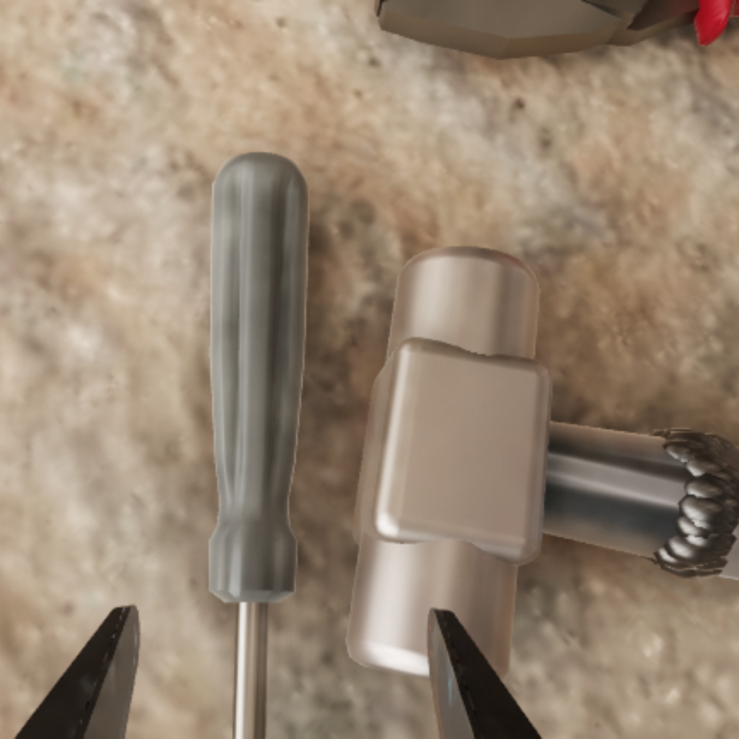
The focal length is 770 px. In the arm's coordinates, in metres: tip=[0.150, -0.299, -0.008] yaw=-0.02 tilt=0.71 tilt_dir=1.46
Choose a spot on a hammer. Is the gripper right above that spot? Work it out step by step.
Hammer: pixel (438, 409)
Where the gripper would land: (263, 600)
Error right in the image ≈ 0.030 m
Error up in the image ≈ 0.033 m
Image right, in the arm's axes = (cos(yaw), sin(yaw)) = (cos(-0.02), sin(-0.02)) = (1.000, -0.020)
Image up, in the arm's axes = (-sin(yaw), cos(yaw)) = (0.020, 1.000)
Move = error right · image right + error up · image up = 0.030 · (1.000, -0.020) + 0.033 · (0.020, 1.000) = (0.031, 0.032) m
New position = tip + move = (0.150, -0.299) + (0.031, 0.032) = (0.181, -0.267) m
Length of the move = √(0.031² + 0.032²) = 0.045 m
Lined up (within 0.02 m)? 0.045 ≥ 0.02, so no
